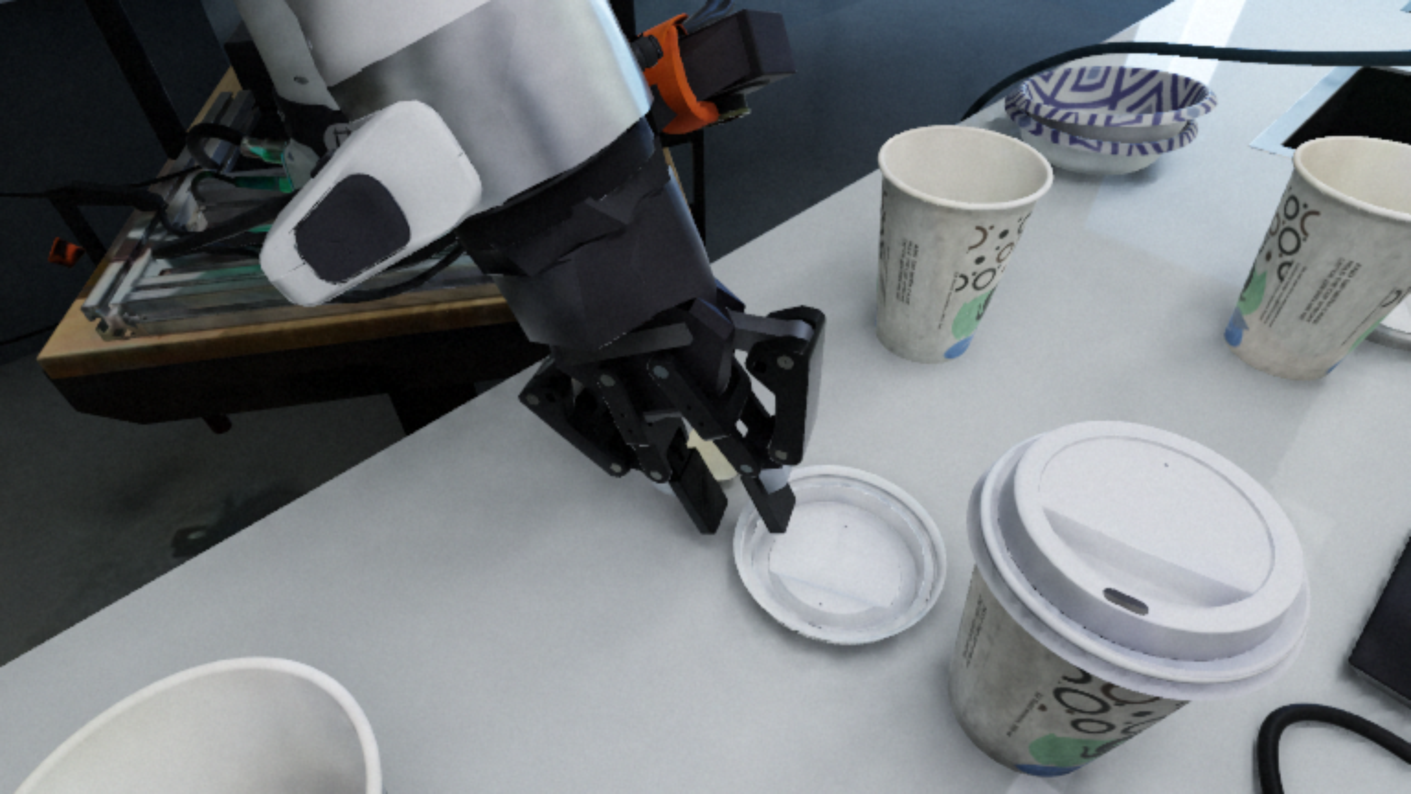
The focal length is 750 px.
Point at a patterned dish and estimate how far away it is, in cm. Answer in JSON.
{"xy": [1055, 144], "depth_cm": 59.9}
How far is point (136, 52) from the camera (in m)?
0.84
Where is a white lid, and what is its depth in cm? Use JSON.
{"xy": [842, 528], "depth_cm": 36.2}
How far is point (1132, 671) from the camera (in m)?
0.19
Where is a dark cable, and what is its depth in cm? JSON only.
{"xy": [1277, 57], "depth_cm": 48.2}
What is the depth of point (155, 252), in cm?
28.8
